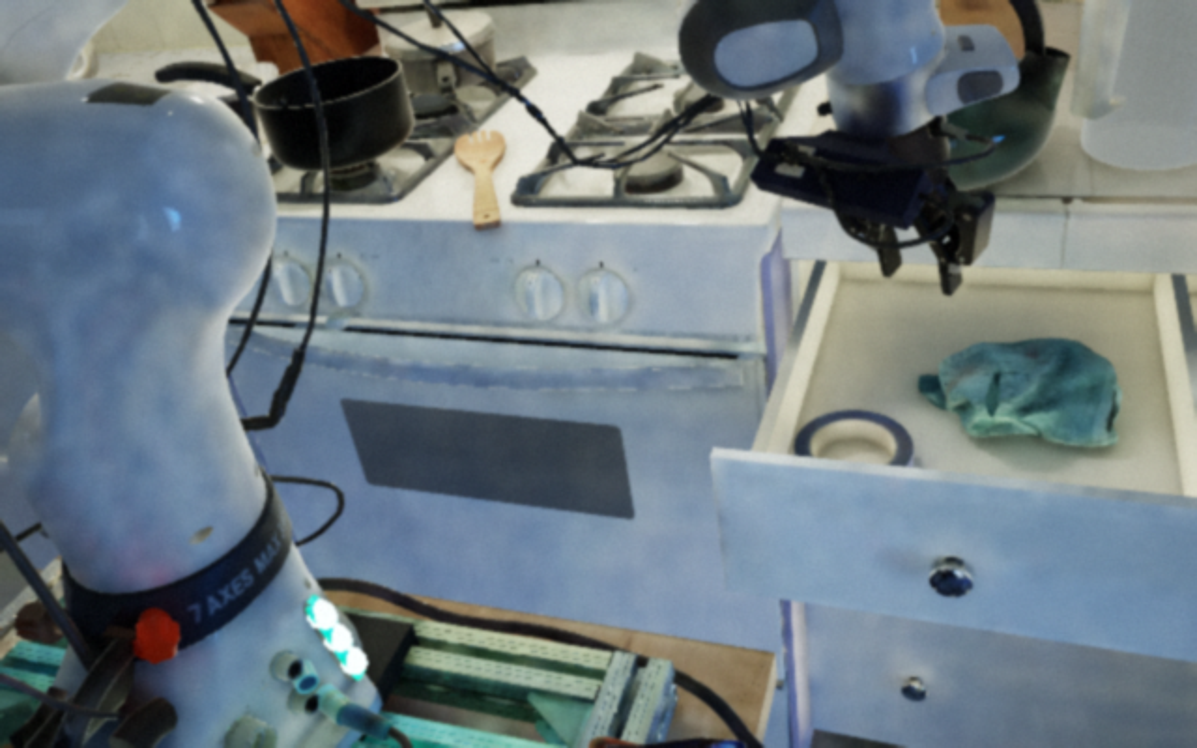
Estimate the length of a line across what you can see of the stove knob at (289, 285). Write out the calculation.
Physical size ≈ 5.6 cm
Opposite edges: (289, 258), (289, 304)
Size in pixels = 304 − 258 = 46 px
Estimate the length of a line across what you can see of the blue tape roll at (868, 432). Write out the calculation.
Physical size ≈ 10.2 cm
Opposite edges: (800, 430), (912, 441)
Size in pixels = √((912 − 800)² + (441 − 430)²) = 113 px
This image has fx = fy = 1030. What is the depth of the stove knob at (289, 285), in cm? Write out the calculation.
Distance = focal length × physical size ÷ size in pixels = 1030 × 5.6 ÷ 46 = 125.4 cm
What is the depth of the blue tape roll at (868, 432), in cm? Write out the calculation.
Distance = focal length × physical size ÷ size in pixels = 1030 × 10.2 ÷ 113 = 93.0 cm
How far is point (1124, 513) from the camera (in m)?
0.720
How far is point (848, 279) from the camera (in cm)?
123.9
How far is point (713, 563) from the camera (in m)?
1.279
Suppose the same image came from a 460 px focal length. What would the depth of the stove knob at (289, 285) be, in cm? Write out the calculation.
Distance = focal length × physical size ÷ size in pixels = 460 × 5.6 ÷ 46 = 56.0 cm
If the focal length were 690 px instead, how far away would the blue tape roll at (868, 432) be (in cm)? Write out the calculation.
Distance = focal length × physical size ÷ size in pixels = 690 × 10.2 ÷ 113 = 62.3 cm
